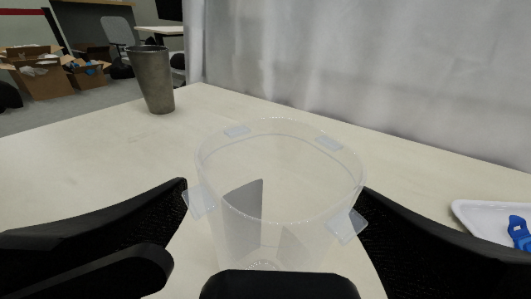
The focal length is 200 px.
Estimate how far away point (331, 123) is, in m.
0.511
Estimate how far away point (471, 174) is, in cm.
37.0
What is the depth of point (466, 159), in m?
0.408
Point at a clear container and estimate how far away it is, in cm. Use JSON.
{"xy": [293, 188], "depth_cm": 15.2}
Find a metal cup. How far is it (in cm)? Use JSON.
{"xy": [146, 60], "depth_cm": 41.2}
